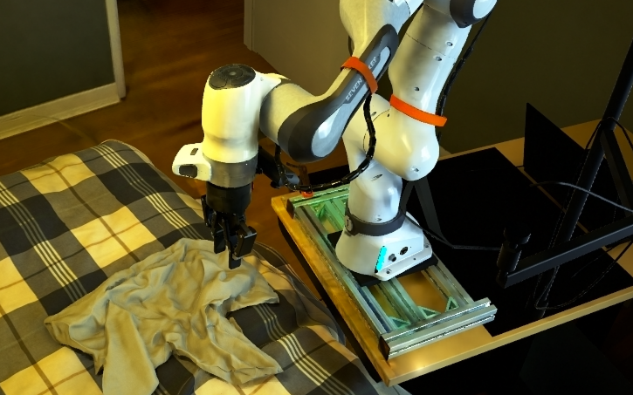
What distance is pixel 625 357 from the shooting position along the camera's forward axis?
248.2 cm

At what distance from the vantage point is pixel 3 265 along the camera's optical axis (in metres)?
1.735

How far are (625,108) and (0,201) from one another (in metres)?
1.917

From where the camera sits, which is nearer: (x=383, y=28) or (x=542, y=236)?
(x=383, y=28)

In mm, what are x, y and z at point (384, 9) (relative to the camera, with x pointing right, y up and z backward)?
(107, 296, -1146)

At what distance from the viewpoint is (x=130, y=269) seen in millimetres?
1740

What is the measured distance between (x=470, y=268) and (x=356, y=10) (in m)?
0.798

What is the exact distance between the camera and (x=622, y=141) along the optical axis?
2195 millimetres

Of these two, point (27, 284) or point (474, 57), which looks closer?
point (27, 284)

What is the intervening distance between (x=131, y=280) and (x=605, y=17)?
1683 millimetres

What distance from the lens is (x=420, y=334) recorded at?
151.5 centimetres

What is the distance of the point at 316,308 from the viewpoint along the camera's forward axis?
6.066 ft

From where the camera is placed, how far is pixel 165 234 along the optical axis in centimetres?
185.7

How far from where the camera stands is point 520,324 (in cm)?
160.4

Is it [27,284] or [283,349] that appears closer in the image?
[283,349]

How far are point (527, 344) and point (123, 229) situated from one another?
119.4 centimetres

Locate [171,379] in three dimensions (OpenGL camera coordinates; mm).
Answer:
(-304, -383, -1542)
